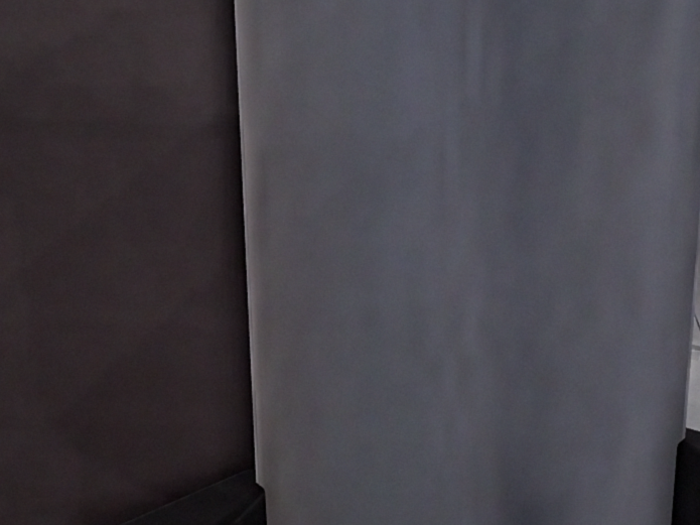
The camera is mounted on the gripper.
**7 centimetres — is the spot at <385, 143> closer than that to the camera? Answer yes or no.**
Yes.

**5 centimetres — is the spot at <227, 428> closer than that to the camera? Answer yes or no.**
No.

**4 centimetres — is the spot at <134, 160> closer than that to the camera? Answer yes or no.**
No.

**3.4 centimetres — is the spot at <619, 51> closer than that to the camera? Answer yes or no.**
No.

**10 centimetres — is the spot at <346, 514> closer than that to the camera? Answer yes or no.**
Yes.

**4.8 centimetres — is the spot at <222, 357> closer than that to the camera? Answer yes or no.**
No.

